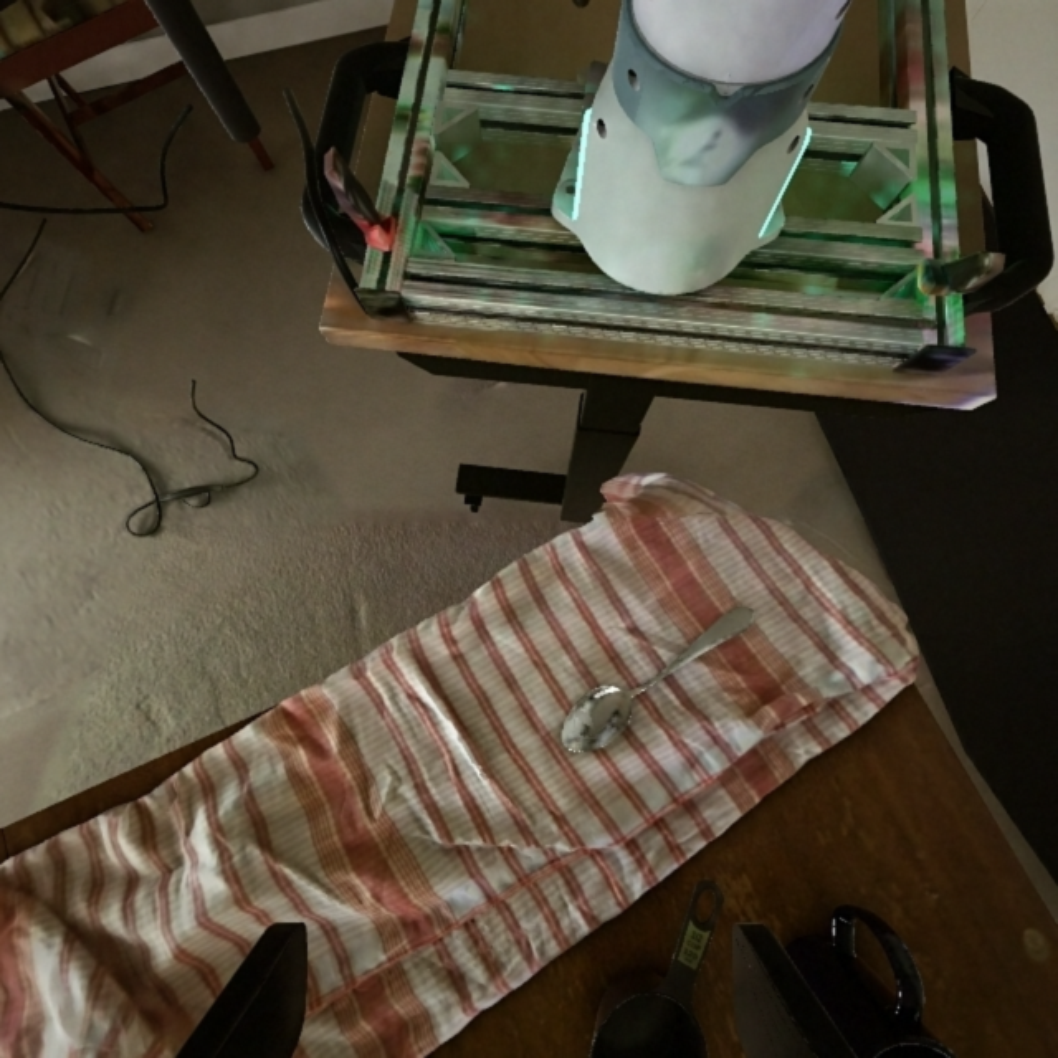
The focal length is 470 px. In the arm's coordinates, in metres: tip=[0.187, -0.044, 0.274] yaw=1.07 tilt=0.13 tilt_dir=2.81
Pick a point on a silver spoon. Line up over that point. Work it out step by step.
Silver spoon: pixel (592, 728)
Going straight down, the gripper lands at: (535, 701)
Gap right in the image ≈ 0.048 m
Gap up in the image ≈ -0.021 m
Image right, in the arm's axes = (cos(yaw), sin(yaw)) = (cos(1.07), sin(1.07)) = (0.480, 0.877)
Image up, in the arm's axes = (-sin(yaw), cos(yaw)) = (-0.877, 0.480)
Move = gap right × image right + gap up × image up = 0.048 × (0.480, 0.877) + (-0.021) × (-0.877, 0.480) = (0.041, 0.032) m
New position = tip + move = (0.187, -0.044) + (0.041, 0.032) = (0.228, -0.012) m
Distance to move = √(0.041² + 0.032²) = 0.052 m
Lined up to begin with (within 0.02 m)? 0.052 ≥ 0.02, so no
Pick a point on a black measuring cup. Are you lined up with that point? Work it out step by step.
Black measuring cup: pixel (667, 1020)
Going straight down, the gripper lands at: (535, 701)
Gap right in the image ≈ 0.101 m
Gap up in the image ≈ -0.236 m
Image right, in the arm's axes = (cos(yaw), sin(yaw)) = (cos(1.07), sin(1.07)) = (0.480, 0.877)
Image up, in the arm's axes = (-sin(yaw), cos(yaw)) = (-0.877, 0.480)
Move = gap right × image right + gap up × image up = 0.101 × (0.480, 0.877) + (-0.236) × (-0.877, 0.480) = (0.255, -0.025) m
New position = tip + move = (0.187, -0.044) + (0.255, -0.025) = (0.442, -0.069) m
Distance to move = √(0.255² + (-0.025)²) = 0.256 m
Lined up (within 0.02 m)? 0.256 ≥ 0.02, so no
